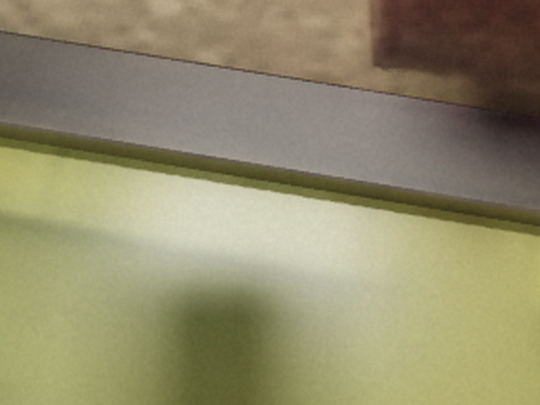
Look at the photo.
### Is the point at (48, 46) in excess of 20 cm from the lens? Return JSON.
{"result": false}

